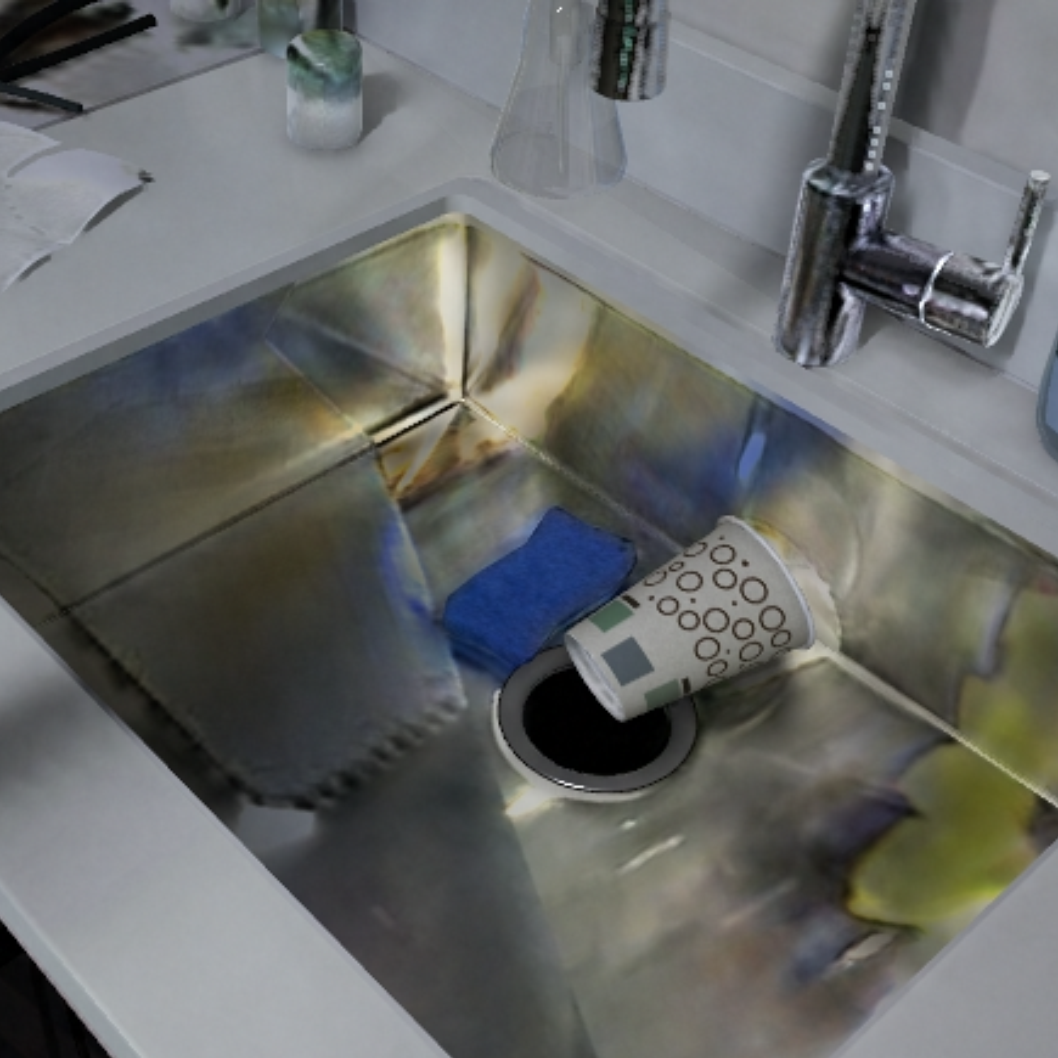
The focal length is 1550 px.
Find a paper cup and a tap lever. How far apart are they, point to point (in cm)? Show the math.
Paper cup: pixel (662, 643), depth ≈ 88.8 cm
Tap lever: pixel (952, 307), depth ≈ 78.4 cm
Gap in the image plane ≈ 21.8 cm
Depth gap = 88.8 − 78.4 = 10.4 cm
Distance = √(gap in the image plane² + depth gap²) = √(21.8² + 10.4²) = 24.2 cm
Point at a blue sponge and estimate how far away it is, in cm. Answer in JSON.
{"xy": [582, 572], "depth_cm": 99.6}
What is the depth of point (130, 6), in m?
1.19
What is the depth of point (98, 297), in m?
0.90
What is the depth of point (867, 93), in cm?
76.3
